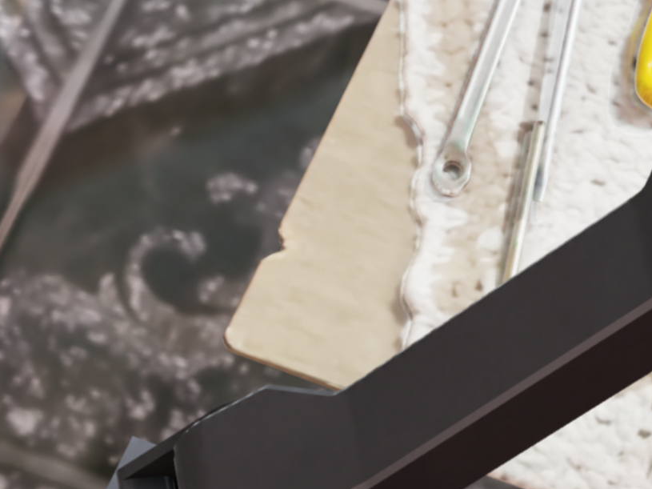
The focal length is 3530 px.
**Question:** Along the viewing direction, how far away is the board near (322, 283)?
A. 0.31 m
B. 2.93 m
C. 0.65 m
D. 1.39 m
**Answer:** D

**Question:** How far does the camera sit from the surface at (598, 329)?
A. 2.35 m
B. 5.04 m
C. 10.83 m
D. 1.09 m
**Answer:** D

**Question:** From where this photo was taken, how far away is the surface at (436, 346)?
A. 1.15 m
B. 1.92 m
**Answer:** A

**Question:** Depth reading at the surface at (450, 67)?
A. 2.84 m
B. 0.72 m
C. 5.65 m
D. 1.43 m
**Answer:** D

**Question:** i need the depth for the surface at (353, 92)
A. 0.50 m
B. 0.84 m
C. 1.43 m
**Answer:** C

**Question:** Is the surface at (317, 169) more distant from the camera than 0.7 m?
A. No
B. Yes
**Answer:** B

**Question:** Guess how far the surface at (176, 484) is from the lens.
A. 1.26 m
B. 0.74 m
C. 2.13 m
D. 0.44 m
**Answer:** A

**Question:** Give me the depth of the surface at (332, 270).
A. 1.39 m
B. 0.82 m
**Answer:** A

